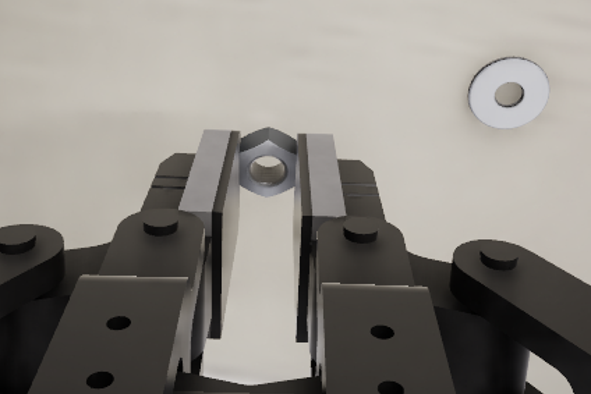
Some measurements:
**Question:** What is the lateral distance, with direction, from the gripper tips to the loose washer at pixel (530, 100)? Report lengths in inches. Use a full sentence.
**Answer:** The side offset from the fingertips to the loose washer at pixel (530, 100) works out to 2.5 inches right.

